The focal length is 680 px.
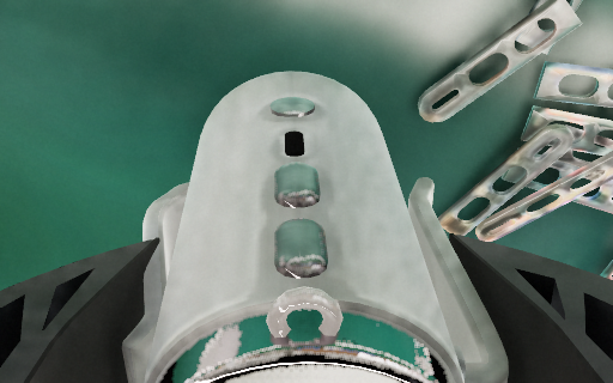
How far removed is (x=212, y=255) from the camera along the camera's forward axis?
0.082m

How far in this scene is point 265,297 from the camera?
7.1 centimetres

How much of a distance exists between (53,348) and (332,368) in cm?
3.4

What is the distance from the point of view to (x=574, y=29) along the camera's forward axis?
0.167 metres

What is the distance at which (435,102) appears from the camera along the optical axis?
0.587 ft

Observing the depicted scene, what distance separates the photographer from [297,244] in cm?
7.6

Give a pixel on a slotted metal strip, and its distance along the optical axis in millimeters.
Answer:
[525,156], 185 millimeters

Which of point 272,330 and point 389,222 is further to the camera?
point 389,222

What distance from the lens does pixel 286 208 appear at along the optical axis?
86mm

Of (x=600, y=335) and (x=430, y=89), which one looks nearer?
(x=600, y=335)

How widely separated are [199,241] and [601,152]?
137mm

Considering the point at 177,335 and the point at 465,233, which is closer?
the point at 177,335

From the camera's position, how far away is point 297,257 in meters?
0.074

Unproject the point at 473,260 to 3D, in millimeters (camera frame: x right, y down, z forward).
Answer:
(27, 11, 108)

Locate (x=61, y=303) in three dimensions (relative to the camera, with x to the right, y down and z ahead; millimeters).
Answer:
(-36, 16, 98)

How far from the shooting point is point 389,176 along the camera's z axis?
10.8 cm
